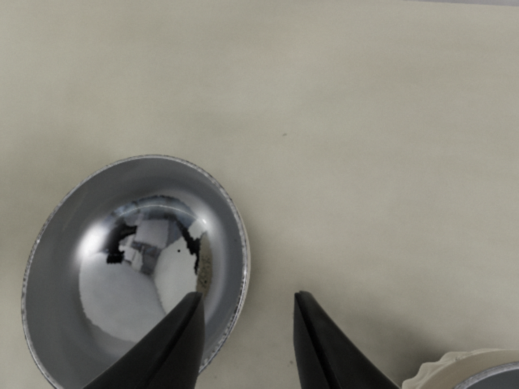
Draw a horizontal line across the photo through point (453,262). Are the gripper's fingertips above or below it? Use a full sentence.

The gripper's fingertips appear below point (453,262) in the photo.

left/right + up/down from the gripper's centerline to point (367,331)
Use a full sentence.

Centering the claw on point (367,331) means moving it 8.1 centimetres right and 6.4 centimetres down.

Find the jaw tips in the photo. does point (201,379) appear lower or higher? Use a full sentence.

Point (201,379) is lower in the photo.

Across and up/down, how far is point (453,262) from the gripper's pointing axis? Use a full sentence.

The in-plane displacement from the gripper axis to point (453,262) amounts to 14.7 centimetres right and 1.9 centimetres down.

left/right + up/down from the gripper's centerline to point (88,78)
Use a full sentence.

Centering the claw on point (88,78) means moving it 20.9 centimetres left and 14.6 centimetres up.

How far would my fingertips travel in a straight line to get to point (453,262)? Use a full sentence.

The gap between the jaw tips and point (453,262) is about 16.3 centimetres.

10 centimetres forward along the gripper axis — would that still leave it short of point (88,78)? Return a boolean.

True

